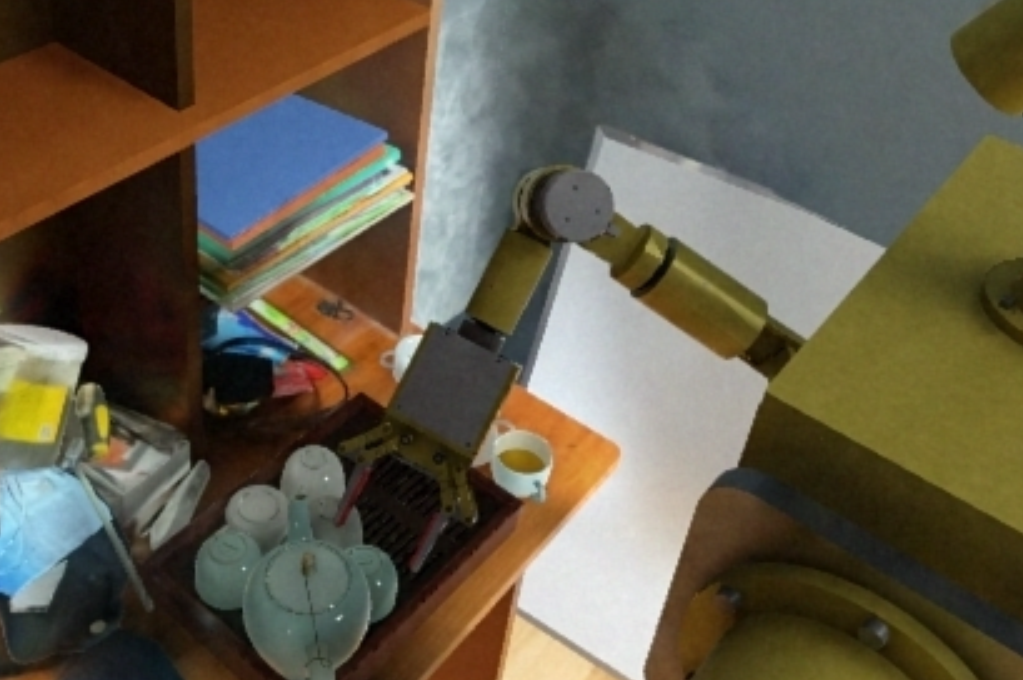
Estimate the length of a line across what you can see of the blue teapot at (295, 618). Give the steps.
True span ≈ 10.8 cm
Endpoints: (255, 649), (361, 570)
Apparent span = √((361 - 255)² + (649 - 570)²) = 132 px
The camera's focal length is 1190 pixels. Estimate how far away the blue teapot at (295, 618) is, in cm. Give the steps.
Depth = focal length · true span / apparent span = 1190 · 10.8 / 132 = 97.4 cm
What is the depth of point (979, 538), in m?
0.468
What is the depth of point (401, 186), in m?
1.307
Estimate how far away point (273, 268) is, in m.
1.186
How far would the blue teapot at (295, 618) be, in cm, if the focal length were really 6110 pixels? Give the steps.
Depth = focal length · true span / apparent span = 6110 · 10.8 / 132 = 499.9 cm
